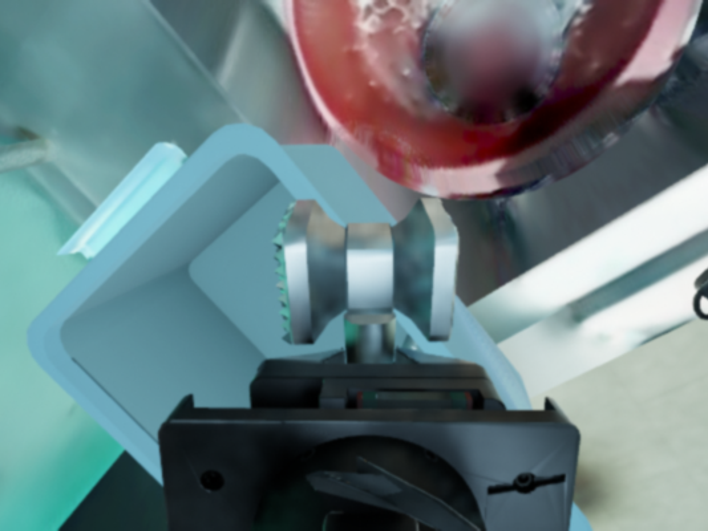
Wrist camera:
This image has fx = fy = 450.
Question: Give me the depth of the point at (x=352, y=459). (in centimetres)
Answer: about 9.7 centimetres

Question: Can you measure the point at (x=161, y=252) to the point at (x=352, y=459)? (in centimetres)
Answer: about 31.1 centimetres

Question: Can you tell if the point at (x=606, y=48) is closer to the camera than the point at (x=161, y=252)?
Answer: no

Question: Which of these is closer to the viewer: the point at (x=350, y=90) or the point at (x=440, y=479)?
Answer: the point at (x=440, y=479)

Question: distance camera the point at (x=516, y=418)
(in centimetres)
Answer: about 10.5 centimetres

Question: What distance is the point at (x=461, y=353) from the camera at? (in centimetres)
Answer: about 33.0 centimetres

